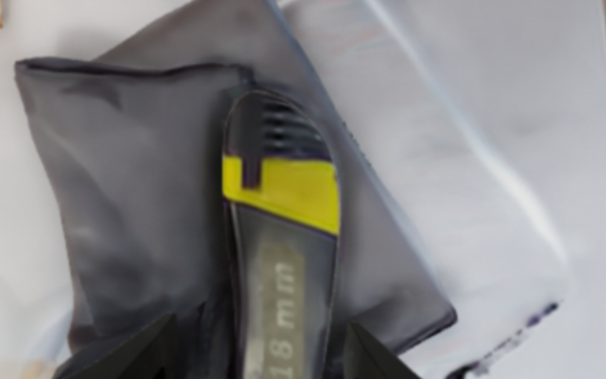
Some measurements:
Q1. I'd like the distance from the camera to the surface at (69, 186).
A1. approximately 137 mm

Q2. How much distance separates the camera from the surface at (336, 241)?
A2. approximately 137 mm

Q3. For this image, determine the depth of the surface at (77, 342).
A3. approximately 135 mm

Q4. Give me the depth of the surface at (267, 214).
A4. approximately 129 mm

Q5. how far away is the surface at (278, 275) from the camera in this shot
A5. approximately 130 mm

Q6. Estimate the camera's range to the surface at (95, 92).
A6. approximately 132 mm

Q7. Let me know the depth of the surface at (232, 157).
A7. approximately 128 mm

